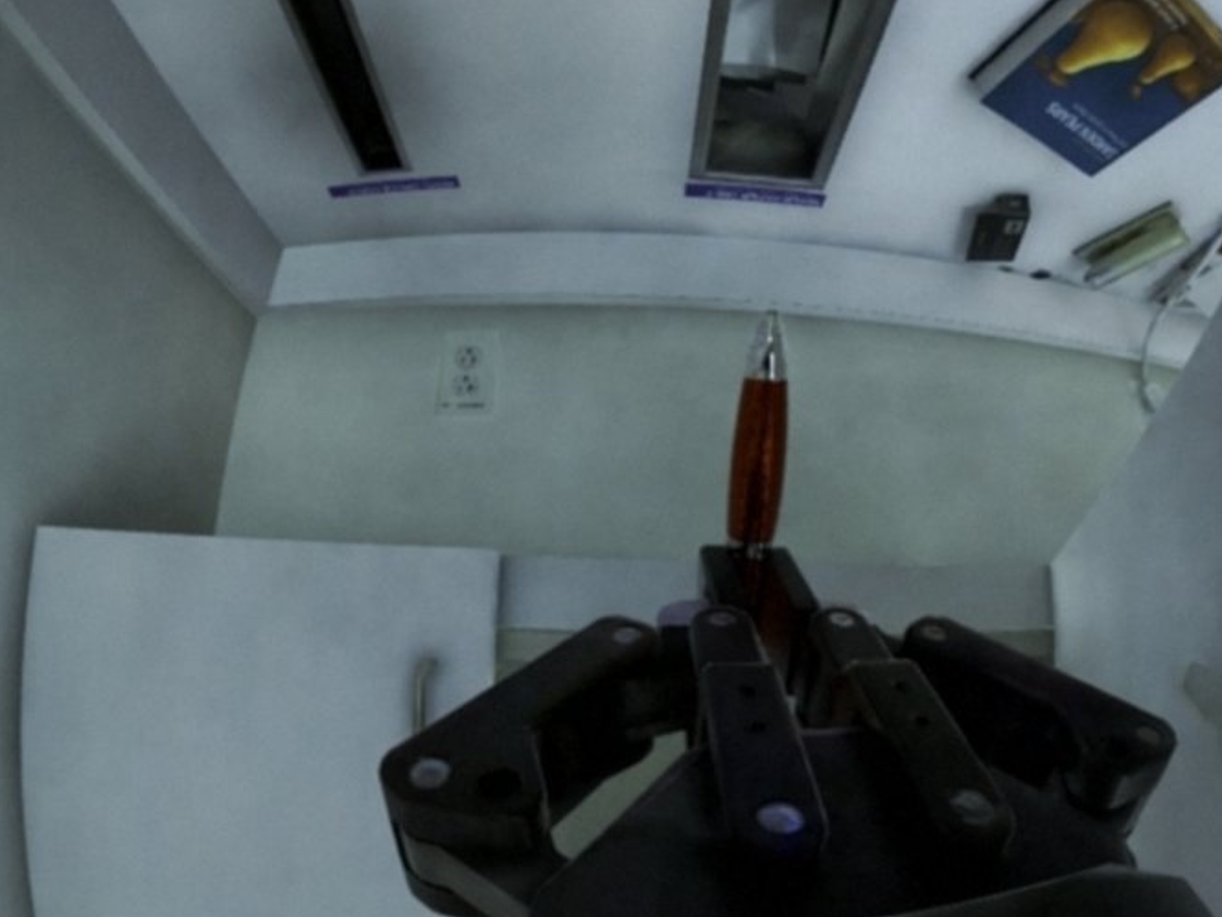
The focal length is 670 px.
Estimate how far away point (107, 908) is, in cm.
35.2
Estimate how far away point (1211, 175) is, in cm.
53.8
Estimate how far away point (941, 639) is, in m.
0.118
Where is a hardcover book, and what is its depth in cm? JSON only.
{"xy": [1149, 67], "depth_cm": 39.3}
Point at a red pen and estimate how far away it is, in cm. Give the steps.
Position in the image: (749, 470)
Edges: (729, 482), (783, 487)
Span in pixels = sqrt((783 - 729)^2 + (487 - 482)^2) = 54 px
True span: about 1.3 cm
Distance = focal length * true span / span in pixels = 670 * 1.3 / 54 = 16.1 cm
